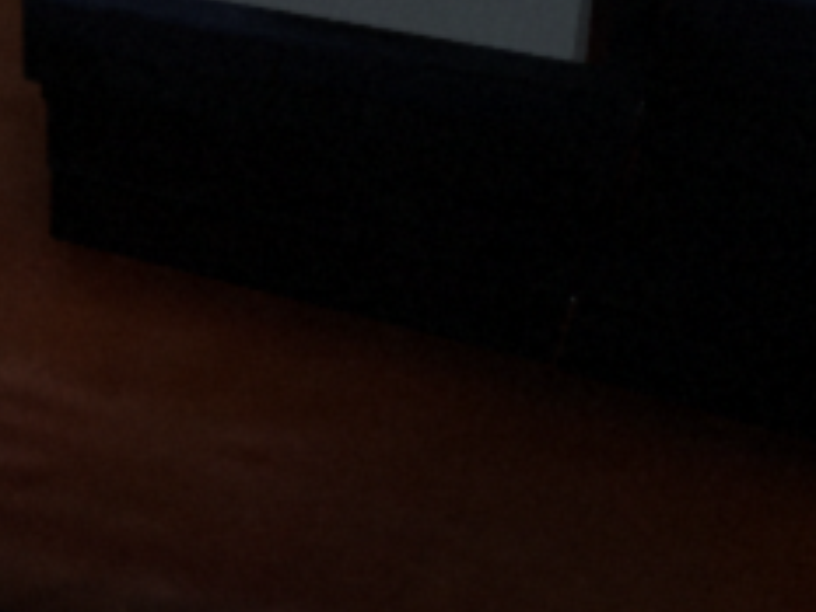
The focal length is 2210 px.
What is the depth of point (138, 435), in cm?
36.5
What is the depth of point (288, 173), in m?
0.357
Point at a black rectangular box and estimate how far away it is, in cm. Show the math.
Location: (513, 309)
Opposite edges: (49, 205), (563, 330)
Size in pixels = sqrt((563 - 49)^2 + (330 - 205)^2) = 529 px
Actual size: about 8.9 cm
Depth = focal length * actual size / size in pixels = 2210 * 8.9 / 529 = 37.2 cm
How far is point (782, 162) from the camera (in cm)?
32.0
